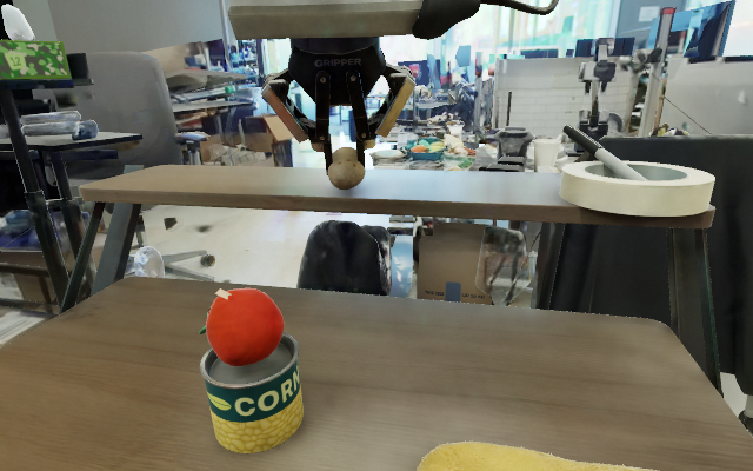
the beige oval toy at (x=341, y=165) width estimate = 3 centimetres
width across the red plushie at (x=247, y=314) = 5 centimetres
